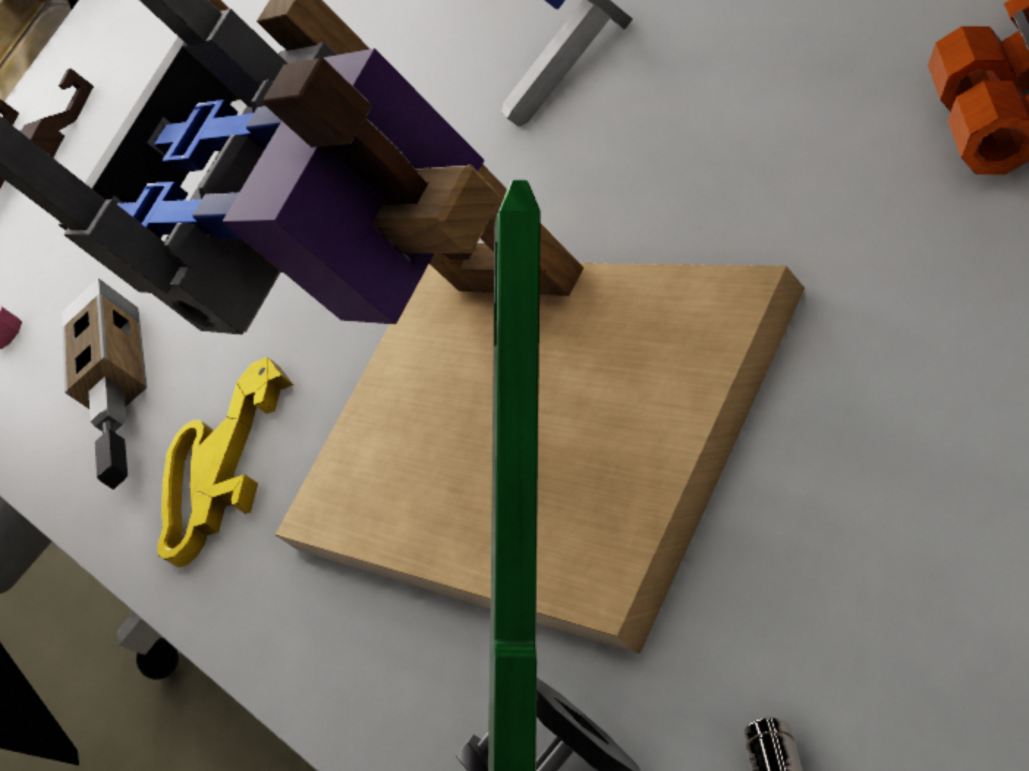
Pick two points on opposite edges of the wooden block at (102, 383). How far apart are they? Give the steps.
Real size ~ 3.9 cm
Edges: (64, 386), (146, 381)
Apparent size = sqrt((146 - 64)**2 + (386 - 381)**2) = 82 px
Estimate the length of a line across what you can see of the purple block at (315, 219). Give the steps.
Real size ~ 5.1 cm
Edges: (253, 167), (410, 297)
Apparent size = sqrt((410 - 253)**2 + (297 - 167)**2) = 204 px
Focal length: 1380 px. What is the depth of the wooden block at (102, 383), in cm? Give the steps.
Distance = focal length * real size / apparent size = 1380 * 3.9 / 82 = 65.6 cm
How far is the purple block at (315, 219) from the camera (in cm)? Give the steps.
Distance = focal length * real size / apparent size = 1380 * 5.1 / 204 = 34.5 cm
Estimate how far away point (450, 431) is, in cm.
47.5
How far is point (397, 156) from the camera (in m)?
0.33
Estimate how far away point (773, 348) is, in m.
0.41
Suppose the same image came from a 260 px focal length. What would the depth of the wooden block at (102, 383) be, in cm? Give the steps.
Distance = focal length * real size / apparent size = 260 * 3.9 / 82 = 12.4 cm
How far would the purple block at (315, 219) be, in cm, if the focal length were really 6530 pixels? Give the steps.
Distance = focal length * real size / apparent size = 6530 * 5.1 / 204 = 163.2 cm
